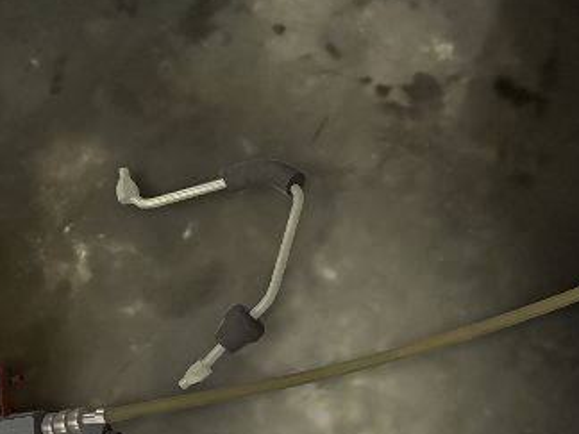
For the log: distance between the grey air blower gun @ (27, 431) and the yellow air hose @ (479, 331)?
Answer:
roughly 14.8 inches
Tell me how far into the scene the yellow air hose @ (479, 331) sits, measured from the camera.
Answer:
Depth: 19.7 inches.
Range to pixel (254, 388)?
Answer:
I'd estimate 20.6 inches.
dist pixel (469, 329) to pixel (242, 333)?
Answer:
Roughly 7.3 inches in a straight line.
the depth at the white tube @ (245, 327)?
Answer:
19.5 inches from the camera.
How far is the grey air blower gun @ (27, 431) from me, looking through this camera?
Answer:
21.2 inches or so.
